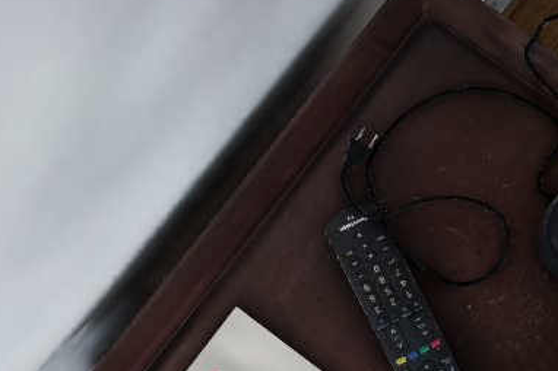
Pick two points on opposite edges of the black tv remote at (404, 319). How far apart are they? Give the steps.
Actual size: about 5.1 cm
Edge pixels: (375, 334), (429, 307)
Size in pixels = sqrt((429 - 375)^2 + (334 - 307)^2) = 60 px
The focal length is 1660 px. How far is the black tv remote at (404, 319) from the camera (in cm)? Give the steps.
Depth = focal length * actual size / size in pixels = 1660 * 5.1 / 60 = 141.1 cm
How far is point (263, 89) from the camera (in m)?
1.455
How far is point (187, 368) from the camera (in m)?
1.430
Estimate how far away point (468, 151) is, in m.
1.449
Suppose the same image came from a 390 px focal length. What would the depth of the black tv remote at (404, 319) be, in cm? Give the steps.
Depth = focal length * actual size / size in pixels = 390 * 5.1 / 60 = 33.1 cm
